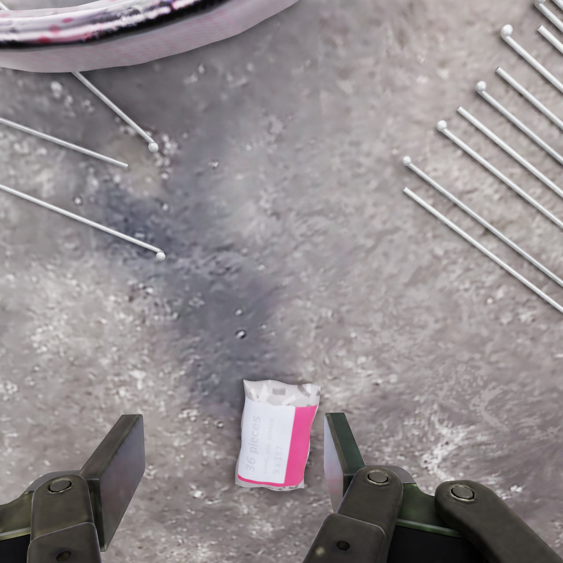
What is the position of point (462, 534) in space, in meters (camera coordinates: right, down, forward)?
(0.038, 0.054, 0.094)

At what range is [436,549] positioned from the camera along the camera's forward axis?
9.9 centimetres

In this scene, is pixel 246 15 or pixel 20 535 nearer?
pixel 20 535

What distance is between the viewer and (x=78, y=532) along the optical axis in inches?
3.31

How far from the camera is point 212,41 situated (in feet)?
0.671

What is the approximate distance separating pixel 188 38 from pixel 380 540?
0.197m

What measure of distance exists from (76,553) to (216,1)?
17.1 centimetres

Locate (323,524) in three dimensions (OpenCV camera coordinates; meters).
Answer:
(0.008, 0.047, 0.086)

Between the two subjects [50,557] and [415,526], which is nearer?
[50,557]

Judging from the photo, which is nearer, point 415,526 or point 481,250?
point 415,526

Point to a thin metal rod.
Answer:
(159, 256)

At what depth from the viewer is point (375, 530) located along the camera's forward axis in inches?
3.29

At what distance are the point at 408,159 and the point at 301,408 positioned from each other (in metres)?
0.163

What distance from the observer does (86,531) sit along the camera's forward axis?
0.277ft

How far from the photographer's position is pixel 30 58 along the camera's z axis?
7.30 inches

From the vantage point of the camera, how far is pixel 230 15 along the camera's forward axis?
0.180 metres

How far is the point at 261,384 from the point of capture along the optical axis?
28.4 centimetres
